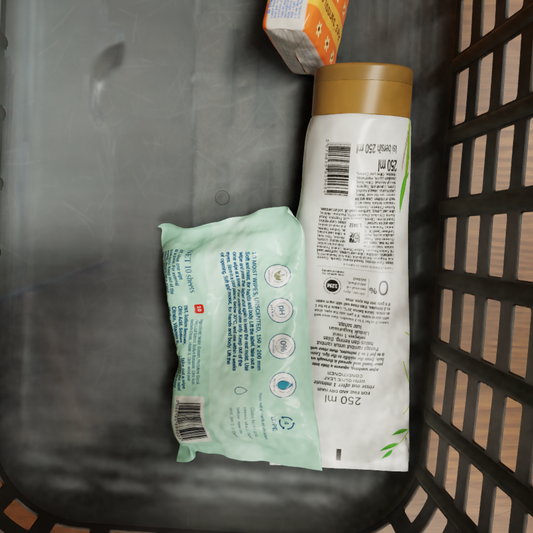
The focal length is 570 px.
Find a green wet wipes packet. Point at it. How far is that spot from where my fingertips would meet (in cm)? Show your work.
Where the fingertips would meet: pixel (272, 460), depth ≈ 9.6 cm
Green wet wipes packet: pixel (259, 317), depth ≈ 28.0 cm
Ahead = object depth − fingertip depth = 28.0 − 9.6 = 18.4 cm
Right of the fingertips ≈ -0.1 cm
Down from the fingertips ≈ -0.8 cm
Distance = √(ahead² + right² + down²) = √(18.4² + (-0.1)² + (-0.8)²) = 18.4 cm
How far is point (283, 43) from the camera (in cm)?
26.2
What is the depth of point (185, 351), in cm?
28.5
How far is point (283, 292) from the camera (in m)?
0.276
